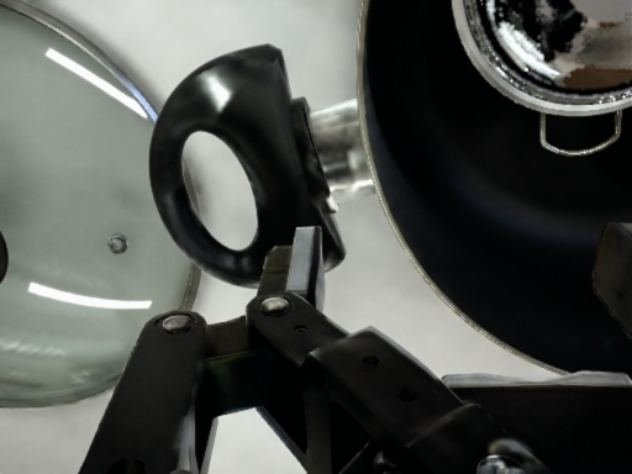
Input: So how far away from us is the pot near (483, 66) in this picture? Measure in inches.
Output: 8 inches.
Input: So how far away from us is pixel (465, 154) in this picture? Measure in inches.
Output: 11 inches.
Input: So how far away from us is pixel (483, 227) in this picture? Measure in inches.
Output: 12 inches.
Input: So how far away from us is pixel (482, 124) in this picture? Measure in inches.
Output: 11 inches.
